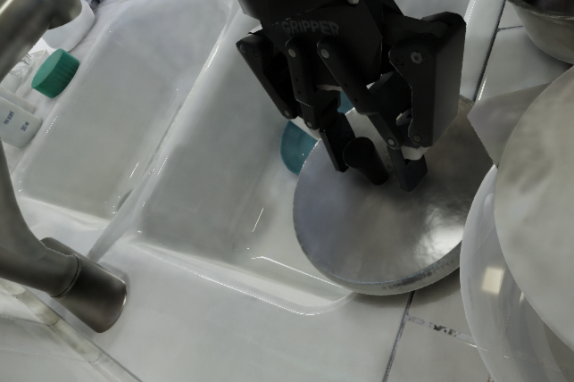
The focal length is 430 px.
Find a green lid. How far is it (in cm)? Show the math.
Position in the image: (50, 83)
Edge pixels: (42, 93), (69, 53)
Size in the image = √((69 - 42)² + (93 - 53)²) = 48 px
Physical size ≈ 9.7 cm
Depth = focal length · physical size / size in the image = 430 · 9.7 / 48 = 86.9 cm
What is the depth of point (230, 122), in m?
0.62
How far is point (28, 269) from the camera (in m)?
0.45
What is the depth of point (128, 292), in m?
0.43
